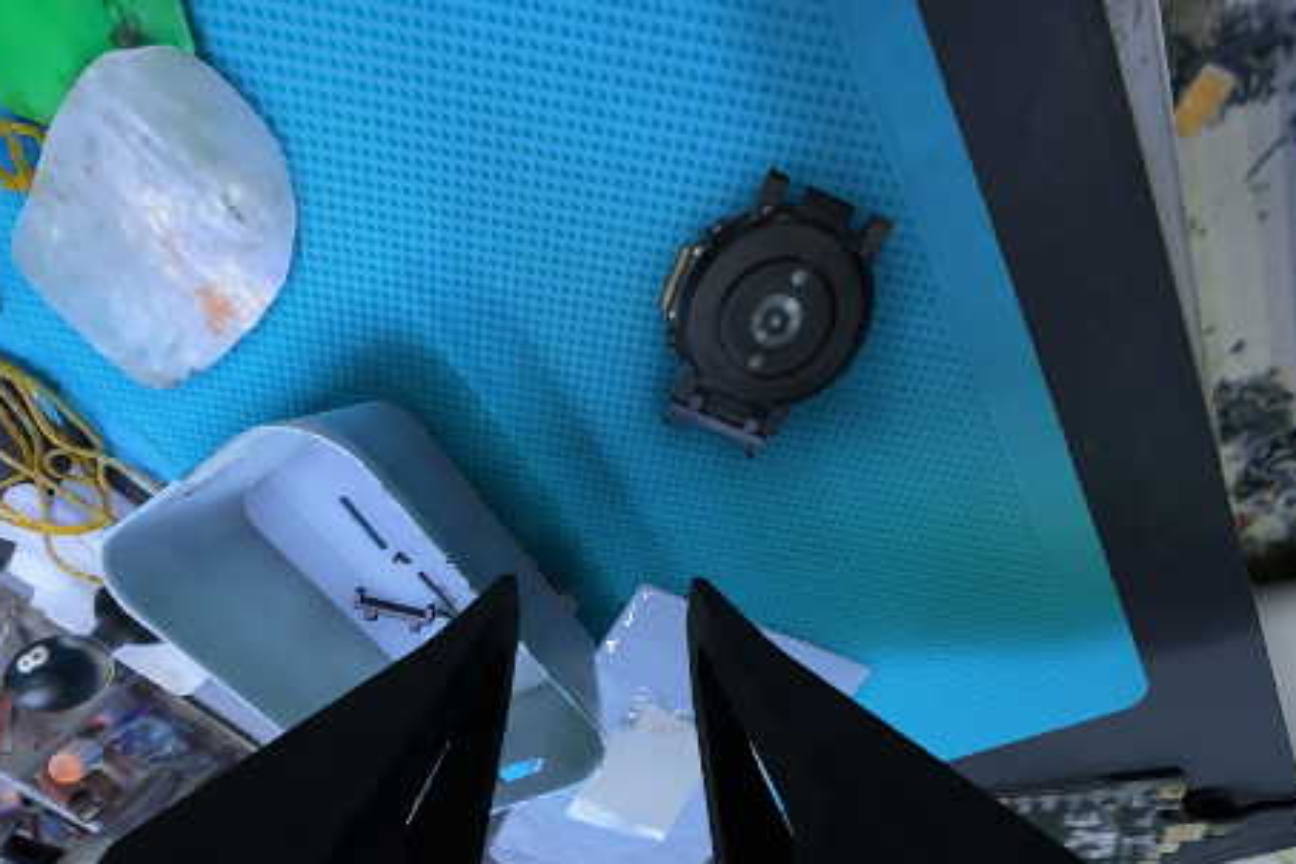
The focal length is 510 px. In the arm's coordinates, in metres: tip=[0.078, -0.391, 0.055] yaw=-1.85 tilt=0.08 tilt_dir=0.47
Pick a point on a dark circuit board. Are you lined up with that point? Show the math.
Dark circuit board: pixel (1131, 836)
Going straight down, the gripper lands at: (614, 497)
Gap right in the picture ≈ 0.221 m
Gap up in the picture ≈ -0.147 m
Picture right, in the arm's axes = (cos(yaw), sin(yaw)) = (cos(-1.85), sin(-1.85)) = (-0.276, -0.961)
Picture up, in the arm's axes = (-sin(yaw), cos(yaw)) = (0.961, -0.276)
Move = gap right · picture right + gap up · picture up = 0.221 · (-0.276, -0.961) + (-0.147) · (0.961, -0.276) = (-0.202, -0.172) m
Goal = tip + move = (0.078, -0.391) + (-0.202, -0.172) = (-0.124, -0.563) m
Length of the move = √((-0.202)² + (-0.172)²) = 0.265 m
Lined up (within 0.02 m)? 0.265 ≥ 0.02, so no
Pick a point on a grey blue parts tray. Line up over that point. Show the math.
Grey blue parts tray: pixel (181, 562)
Going straight down, the gripper lands at: (614, 497)
Gap right in the picture ≈ -0.122 m
Gap up in the picture ≈ -0.012 m
Picture right, in the arm's axes = (cos(yaw), sin(yaw)) = (cos(-1.85), sin(-1.85)) = (-0.276, -0.961)
Picture up, in the arm's axes = (-sin(yaw), cos(yaw)) = (0.961, -0.276)
Move = gap right · picture right + gap up · picture up = -0.122 · (-0.276, -0.961) + (-0.012) · (0.961, -0.276) = (0.022, 0.121) m
Goal = tip + move = (0.078, -0.391) + (0.022, 0.121) = (0.100, -0.270) m
Length of the move = √(0.022² + 0.121²) = 0.123 m
Lined up already (within 0.02 m)? 0.123 ≥ 0.02, so no
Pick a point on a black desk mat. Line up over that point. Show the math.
Black desk mat: pixel (1094, 281)
Going straight down, the gripper lands at: (614, 497)
Gap right in the picture ≈ 0.115 m
Gap up in the picture ≈ 0.064 m
Picture right, in the arm's axes = (cos(yaw), sin(yaw)) = (cos(-1.85), sin(-1.85)) = (-0.276, -0.961)
Picture up, in the arm's axes = (-sin(yaw), cos(yaw)) = (0.961, -0.276)
Move = gap right · picture right + gap up · picture up = 0.115 · (-0.276, -0.961) + 0.064 · (0.961, -0.276) = (0.030, -0.128) m
Goal = tip + move = (0.078, -0.391) + (0.030, -0.128) = (0.108, -0.519) m
Length of the move = √(0.030² + (-0.128)²) = 0.131 m
Lined up already (within 0.02 m)? 0.131 ≥ 0.02, so no
